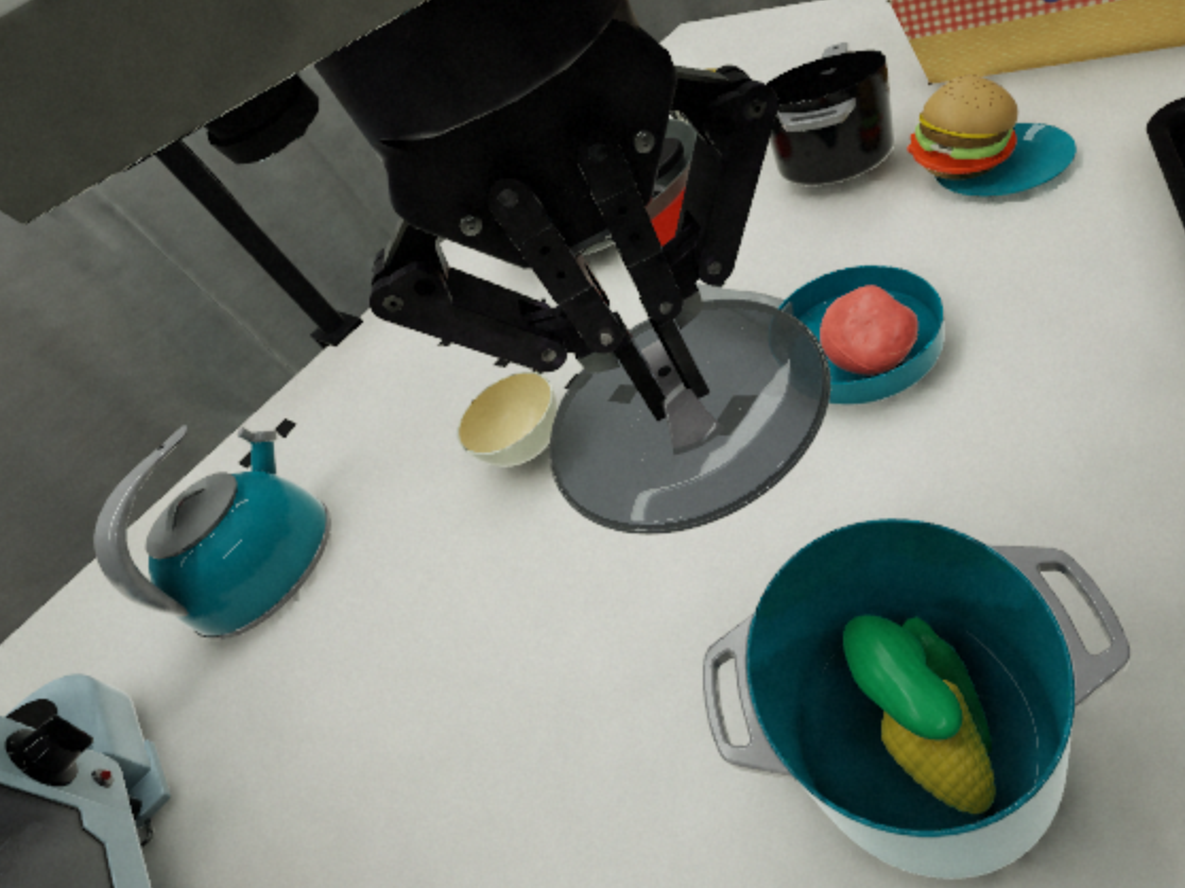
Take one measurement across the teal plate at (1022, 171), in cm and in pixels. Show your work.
Real span: about 9.7 cm
Edges: (967, 195), (1064, 131)
Apparent span = sqrt((1064 - 967)^2 + (195 - 131)^2) = 116 px
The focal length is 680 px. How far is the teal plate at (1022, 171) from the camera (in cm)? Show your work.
Distance from the camera = focal length * real span / apparent span = 680 * 9.7 / 116 = 56.9 cm
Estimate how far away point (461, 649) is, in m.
0.424
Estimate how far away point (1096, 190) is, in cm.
49.6
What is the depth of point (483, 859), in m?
0.333
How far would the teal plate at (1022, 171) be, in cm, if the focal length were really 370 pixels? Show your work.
Distance from the camera = focal length * real span / apparent span = 370 * 9.7 / 116 = 30.9 cm
